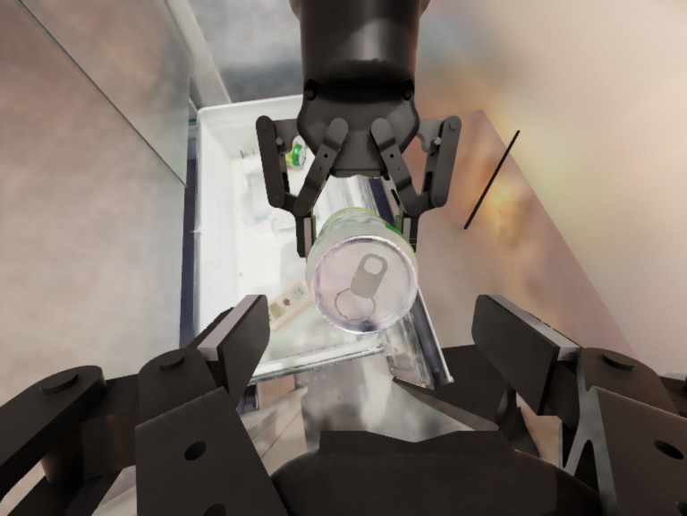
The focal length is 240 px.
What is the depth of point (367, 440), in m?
0.040
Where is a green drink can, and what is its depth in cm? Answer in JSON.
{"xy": [366, 255], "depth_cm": 12.3}
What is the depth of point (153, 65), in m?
0.418
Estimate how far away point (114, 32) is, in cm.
33.4
